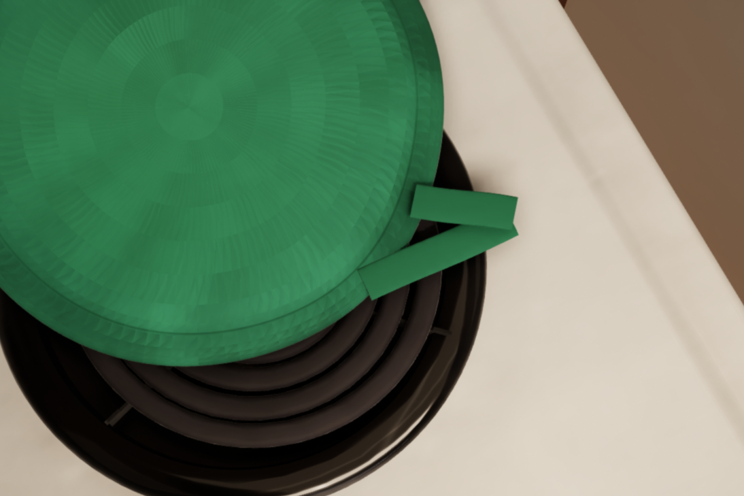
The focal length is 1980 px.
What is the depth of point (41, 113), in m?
0.74
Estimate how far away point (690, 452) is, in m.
0.74
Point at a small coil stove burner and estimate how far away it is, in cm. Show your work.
Position in the image: (345, 335)
Edges: (120, 407), (422, 345)
Apparent size = sqrt((422 - 120)**2 + (407 - 345)**2) = 308 px
Physical size ~ 11.5 cm
Depth = focal length * physical size / apparent size = 1980 * 11.5 / 308 = 73.9 cm
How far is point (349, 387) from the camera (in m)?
0.73
